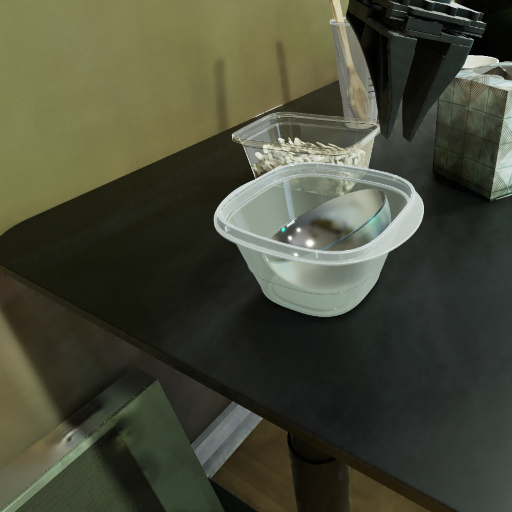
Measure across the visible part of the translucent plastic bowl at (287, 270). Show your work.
Actual span ≈ 16.2 cm
Edges: (255, 278), (393, 174)
Apparent span = √((393 − 255)² + (278 − 174)²) = 173 px
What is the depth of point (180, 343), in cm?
38.7
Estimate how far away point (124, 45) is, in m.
0.660
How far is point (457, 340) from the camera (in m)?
0.368
